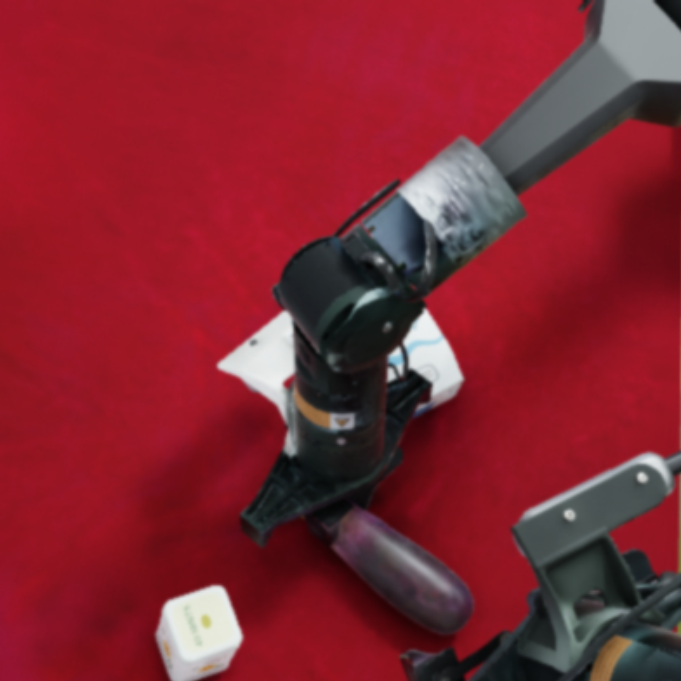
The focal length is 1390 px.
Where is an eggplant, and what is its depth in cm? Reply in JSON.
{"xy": [388, 574], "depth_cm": 95.4}
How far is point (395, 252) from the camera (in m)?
0.763
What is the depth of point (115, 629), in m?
0.950
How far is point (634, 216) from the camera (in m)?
1.133
